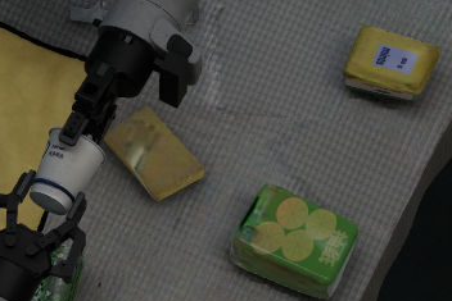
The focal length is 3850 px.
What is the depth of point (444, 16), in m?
4.855
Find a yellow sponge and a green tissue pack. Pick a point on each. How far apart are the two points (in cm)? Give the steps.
Yellow sponge: pixel (138, 144), depth ~ 477.1 cm
Green tissue pack: pixel (292, 244), depth ~ 467.5 cm
Gap in the image plane ~ 22.2 cm
Depth gap = 477.1 - 467.5 = 9.6 cm
Distance = sqrt(gap in the image plane**2 + depth gap**2) = sqrt(22.2**2 + 9.6**2) = 24.2 cm
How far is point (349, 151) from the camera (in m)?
4.789
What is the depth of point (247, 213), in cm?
469.3
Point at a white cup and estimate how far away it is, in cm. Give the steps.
Location: (77, 168)
Edges: (39, 163), (88, 181)
Apparent span = sqrt((88 - 39)**2 + (181 - 163)**2) = 52 px
Physical span ~ 6.0 cm
Depth = focal length * physical span / apparent span = 3850 * 6.0 / 52 = 444.2 cm
